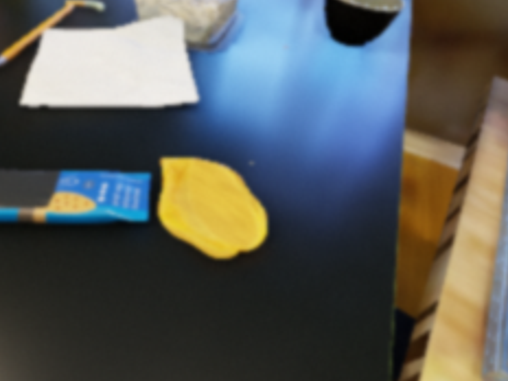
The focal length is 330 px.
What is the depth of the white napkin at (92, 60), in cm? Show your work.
Physical size ≈ 16.6 cm
Endpoints: (35, 60), (188, 60)
Apparent size = 188 - 35 = 153 px
Distance from the camera = focal length × physical size / apparent size = 330 × 16.6 / 153 = 35.8 cm
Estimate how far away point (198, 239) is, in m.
0.230
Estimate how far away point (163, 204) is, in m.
0.251
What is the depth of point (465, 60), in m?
1.307
